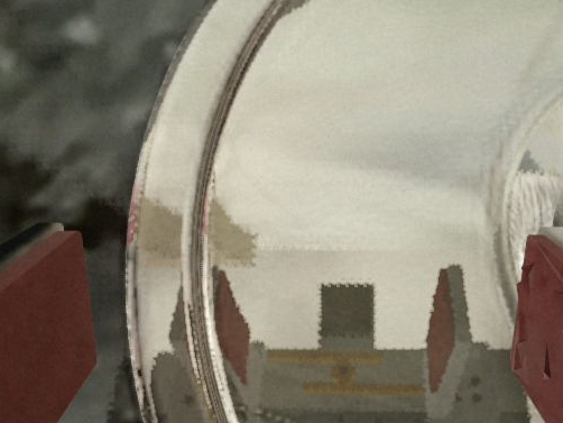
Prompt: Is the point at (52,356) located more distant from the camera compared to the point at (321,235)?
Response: no

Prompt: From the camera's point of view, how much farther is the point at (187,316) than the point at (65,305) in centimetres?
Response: 3.9

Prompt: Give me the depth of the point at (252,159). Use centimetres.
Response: 11.3

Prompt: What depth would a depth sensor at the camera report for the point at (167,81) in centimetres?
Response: 12.1

